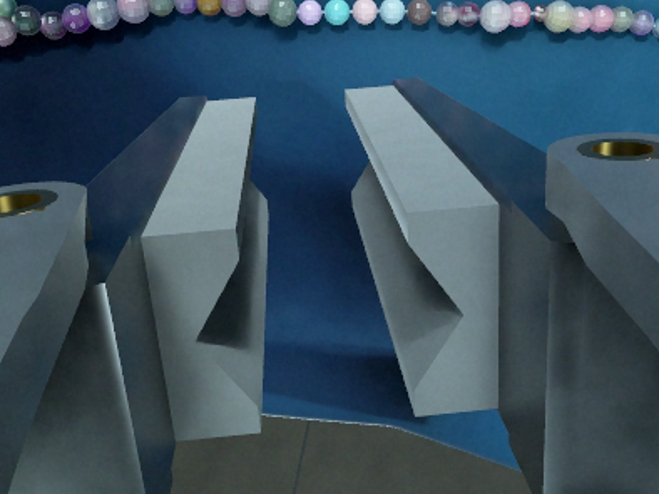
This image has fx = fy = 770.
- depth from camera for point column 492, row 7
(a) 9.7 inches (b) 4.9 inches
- a
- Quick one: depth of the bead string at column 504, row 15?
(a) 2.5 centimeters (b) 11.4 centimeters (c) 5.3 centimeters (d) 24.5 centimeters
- d
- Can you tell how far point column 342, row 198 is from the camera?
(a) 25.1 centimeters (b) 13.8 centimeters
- a
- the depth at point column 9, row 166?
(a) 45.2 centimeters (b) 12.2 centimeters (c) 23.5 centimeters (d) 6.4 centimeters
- c
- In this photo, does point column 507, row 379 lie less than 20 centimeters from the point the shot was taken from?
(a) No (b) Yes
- b
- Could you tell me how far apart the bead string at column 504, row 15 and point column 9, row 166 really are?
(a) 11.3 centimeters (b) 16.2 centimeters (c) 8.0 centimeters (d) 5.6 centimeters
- b
